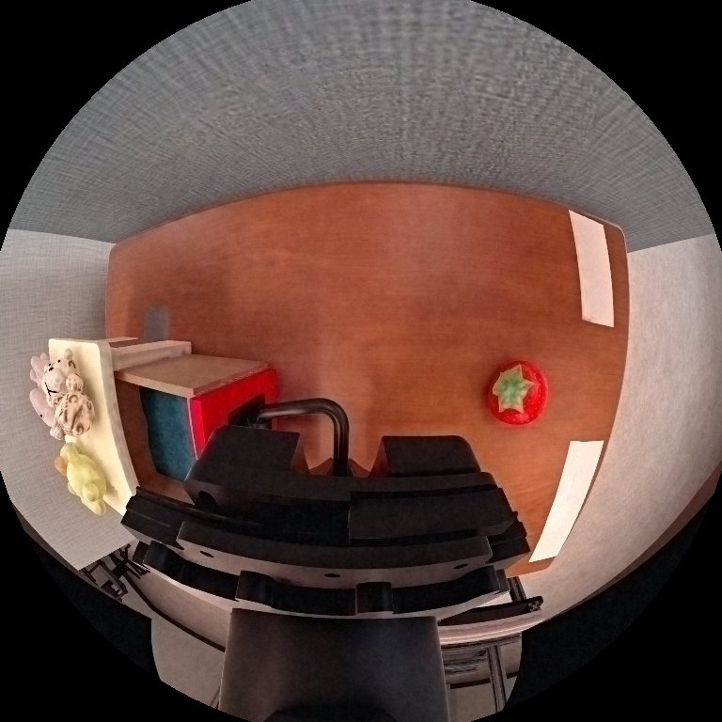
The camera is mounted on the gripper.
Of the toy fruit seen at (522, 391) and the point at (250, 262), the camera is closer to the toy fruit seen at (522, 391).
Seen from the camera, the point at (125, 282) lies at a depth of 20.3 cm.
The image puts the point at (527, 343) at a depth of 16.3 cm.
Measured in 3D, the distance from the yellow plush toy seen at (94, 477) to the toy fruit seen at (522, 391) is 31.1 cm.
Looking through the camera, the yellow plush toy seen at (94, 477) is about 10.8 cm away.
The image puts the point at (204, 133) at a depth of 9.2 cm.
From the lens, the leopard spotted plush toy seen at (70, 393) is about 8.7 cm away.
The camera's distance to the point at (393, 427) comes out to 18.5 cm.
